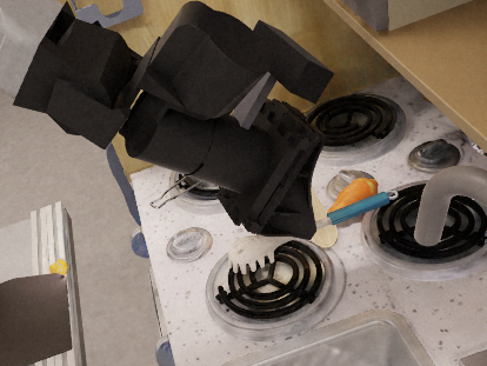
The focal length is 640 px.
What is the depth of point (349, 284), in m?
0.616
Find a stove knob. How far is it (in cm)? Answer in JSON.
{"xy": [186, 243], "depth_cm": 70.8}
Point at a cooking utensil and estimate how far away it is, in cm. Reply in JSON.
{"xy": [255, 247], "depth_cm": 58.6}
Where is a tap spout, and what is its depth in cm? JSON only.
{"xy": [435, 215], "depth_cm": 43.4}
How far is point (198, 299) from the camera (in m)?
0.658
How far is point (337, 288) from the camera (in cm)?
61.4
